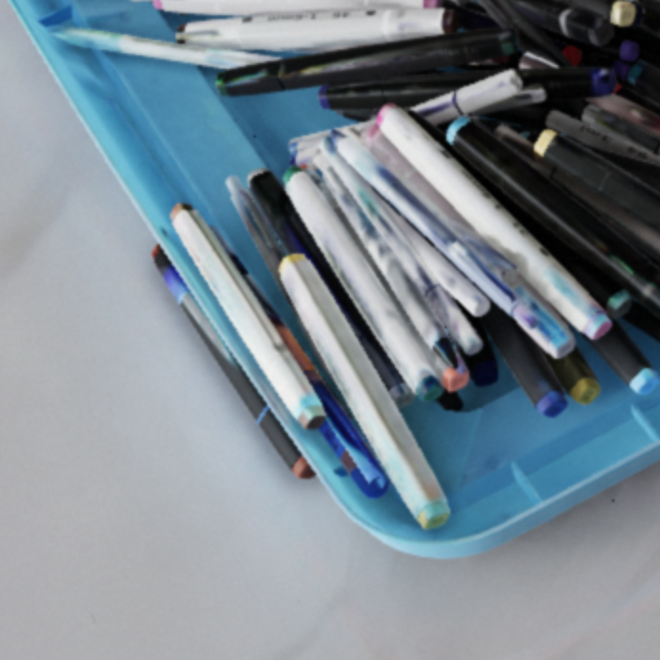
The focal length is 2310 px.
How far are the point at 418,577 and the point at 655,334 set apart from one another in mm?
151

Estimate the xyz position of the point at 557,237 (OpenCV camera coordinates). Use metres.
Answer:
(0.101, -0.041, 1.023)

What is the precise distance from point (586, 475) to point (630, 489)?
20 mm

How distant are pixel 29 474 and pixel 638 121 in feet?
1.059

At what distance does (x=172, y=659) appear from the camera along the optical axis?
0.987m

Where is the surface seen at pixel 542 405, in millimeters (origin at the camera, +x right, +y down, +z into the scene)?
(92, 33, 999)

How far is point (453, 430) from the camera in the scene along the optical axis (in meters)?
1.017

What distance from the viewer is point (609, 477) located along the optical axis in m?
0.982

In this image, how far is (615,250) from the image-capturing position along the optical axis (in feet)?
3.295

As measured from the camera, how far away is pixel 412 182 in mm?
1047

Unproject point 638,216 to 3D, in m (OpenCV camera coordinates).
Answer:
(0.136, -0.050, 1.018)

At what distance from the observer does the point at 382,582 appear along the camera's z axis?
3.257 ft

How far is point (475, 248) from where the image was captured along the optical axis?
3.342ft

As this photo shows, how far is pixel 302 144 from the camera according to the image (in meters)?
1.119

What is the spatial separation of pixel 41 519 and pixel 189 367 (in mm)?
100

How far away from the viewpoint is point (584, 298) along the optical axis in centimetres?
99.7

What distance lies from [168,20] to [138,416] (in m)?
0.245

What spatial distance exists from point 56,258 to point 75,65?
4.79 inches
